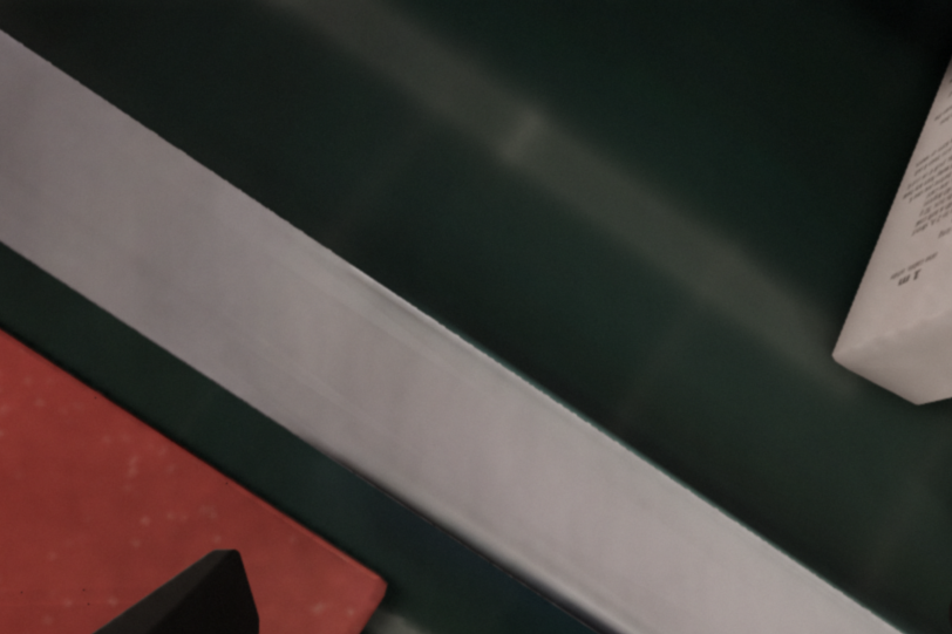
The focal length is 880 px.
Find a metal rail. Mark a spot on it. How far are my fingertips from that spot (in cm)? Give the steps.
Where the fingertips would meet: at (605, 580), depth ≈ 11.2 cm
Metal rail: at (584, 551), depth ≈ 20.9 cm
Forward = object depth - fingertip depth = 20.9 - 11.2 = 9.7 cm
Right of the fingertips ≈ -0.3 cm
Down from the fingertips ≈ 1.6 cm
Straight-line distance = √(forward² + right² + down²) = √(9.7² + (-0.3)² + 1.6²) = 9.8 cm
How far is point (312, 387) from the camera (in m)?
0.20
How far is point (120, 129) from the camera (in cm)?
20.4
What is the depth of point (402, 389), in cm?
20.6
